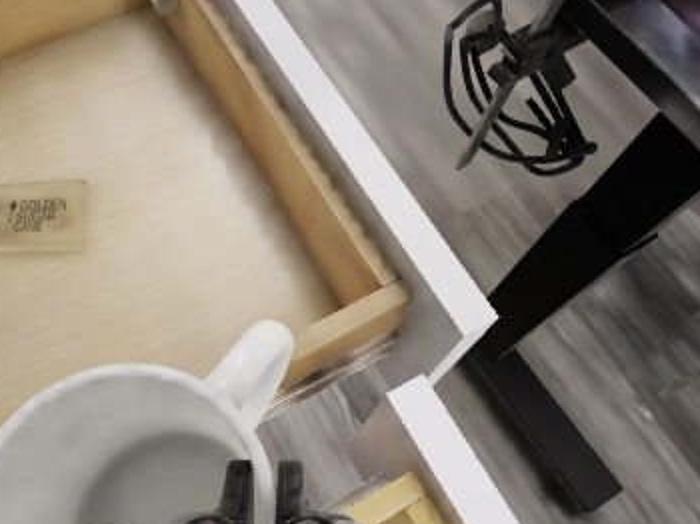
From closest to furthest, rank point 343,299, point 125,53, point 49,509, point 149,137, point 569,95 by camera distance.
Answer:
point 49,509 < point 343,299 < point 149,137 < point 125,53 < point 569,95

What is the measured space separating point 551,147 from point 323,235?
0.310 metres

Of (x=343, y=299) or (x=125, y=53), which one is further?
(x=125, y=53)

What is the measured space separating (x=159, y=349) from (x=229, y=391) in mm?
204

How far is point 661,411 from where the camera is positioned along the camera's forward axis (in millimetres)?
1131

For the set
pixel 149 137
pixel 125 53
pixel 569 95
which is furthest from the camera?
pixel 569 95

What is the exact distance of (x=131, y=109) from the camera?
16.65 inches

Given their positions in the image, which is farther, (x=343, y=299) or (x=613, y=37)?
(x=613, y=37)

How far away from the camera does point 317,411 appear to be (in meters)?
1.063

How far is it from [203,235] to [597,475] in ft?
2.743

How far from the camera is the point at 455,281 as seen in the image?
0.279 m

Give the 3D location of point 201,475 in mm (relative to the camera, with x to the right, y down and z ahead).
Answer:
(-57, 81, 224)

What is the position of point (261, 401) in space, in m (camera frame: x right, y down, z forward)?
(-0.033, 0.050, 0.215)

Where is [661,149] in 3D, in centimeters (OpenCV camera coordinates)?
(26.5, -9.7, 56.0)

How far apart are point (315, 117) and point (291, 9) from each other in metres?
1.265

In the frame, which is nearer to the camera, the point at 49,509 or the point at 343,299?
the point at 49,509

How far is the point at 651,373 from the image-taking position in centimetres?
116.0

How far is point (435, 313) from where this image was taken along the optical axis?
0.935 ft

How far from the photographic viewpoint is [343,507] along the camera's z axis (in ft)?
0.956

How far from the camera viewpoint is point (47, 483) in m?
0.176

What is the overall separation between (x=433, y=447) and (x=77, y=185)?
288 mm

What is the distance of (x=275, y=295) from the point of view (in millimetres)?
376

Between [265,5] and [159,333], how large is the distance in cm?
19.8
